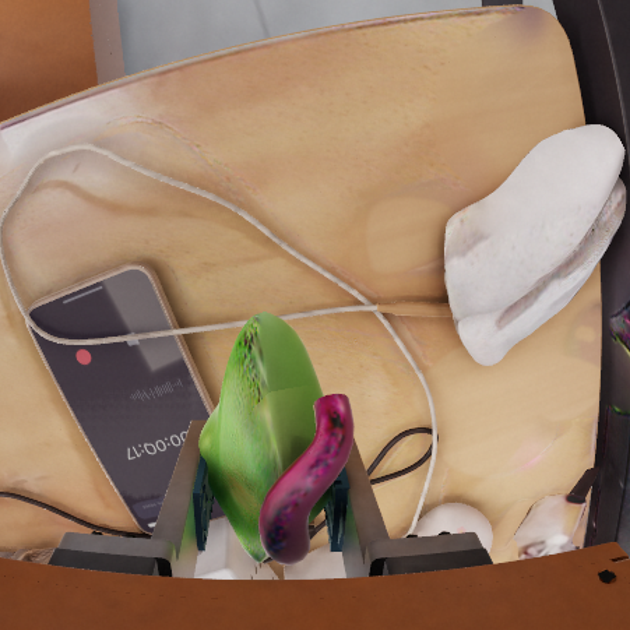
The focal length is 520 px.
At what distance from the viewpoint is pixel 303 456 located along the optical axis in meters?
0.121

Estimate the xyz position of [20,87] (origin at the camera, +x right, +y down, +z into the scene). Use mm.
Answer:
(-425, -338, 622)

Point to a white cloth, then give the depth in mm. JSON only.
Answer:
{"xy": [503, 296], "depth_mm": 272}

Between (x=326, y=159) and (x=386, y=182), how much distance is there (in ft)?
0.110

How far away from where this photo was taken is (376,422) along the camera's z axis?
305mm

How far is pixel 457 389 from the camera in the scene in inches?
12.02

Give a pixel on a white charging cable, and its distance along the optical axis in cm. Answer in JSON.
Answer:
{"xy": [435, 310], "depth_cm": 27.9}

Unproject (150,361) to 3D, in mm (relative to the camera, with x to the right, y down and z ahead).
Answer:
(-87, 24, 263)

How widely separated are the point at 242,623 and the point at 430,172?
236 mm

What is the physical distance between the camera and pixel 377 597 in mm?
86

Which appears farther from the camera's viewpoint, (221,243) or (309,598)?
(221,243)

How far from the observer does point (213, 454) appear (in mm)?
146

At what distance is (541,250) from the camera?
26.3cm

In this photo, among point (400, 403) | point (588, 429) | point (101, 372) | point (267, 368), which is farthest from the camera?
point (588, 429)

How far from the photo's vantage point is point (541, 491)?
345 mm

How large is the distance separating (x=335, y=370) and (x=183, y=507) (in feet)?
0.567

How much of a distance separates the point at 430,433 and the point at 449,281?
99 mm

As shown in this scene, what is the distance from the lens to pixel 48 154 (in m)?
0.221

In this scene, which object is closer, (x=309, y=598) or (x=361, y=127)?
(x=309, y=598)
